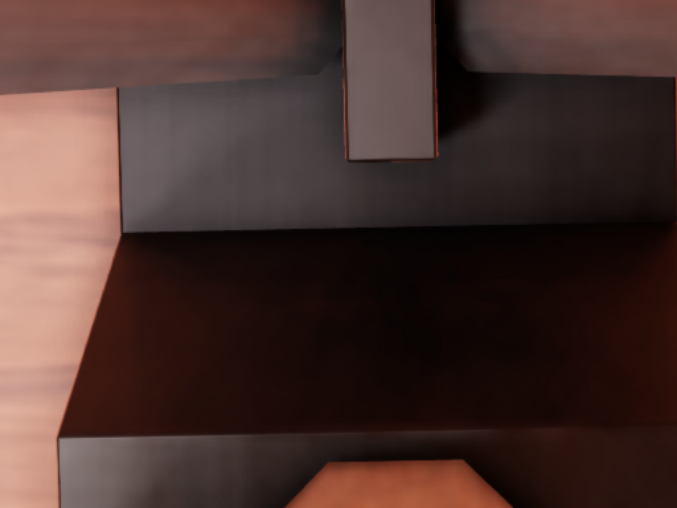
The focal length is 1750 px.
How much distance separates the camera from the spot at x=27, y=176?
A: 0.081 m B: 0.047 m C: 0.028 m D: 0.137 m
D

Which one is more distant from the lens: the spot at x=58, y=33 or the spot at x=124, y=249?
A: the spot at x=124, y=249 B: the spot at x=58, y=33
A

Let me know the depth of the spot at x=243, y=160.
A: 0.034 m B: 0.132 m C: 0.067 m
B

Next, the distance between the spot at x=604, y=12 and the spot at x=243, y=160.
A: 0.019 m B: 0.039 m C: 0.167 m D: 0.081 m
B

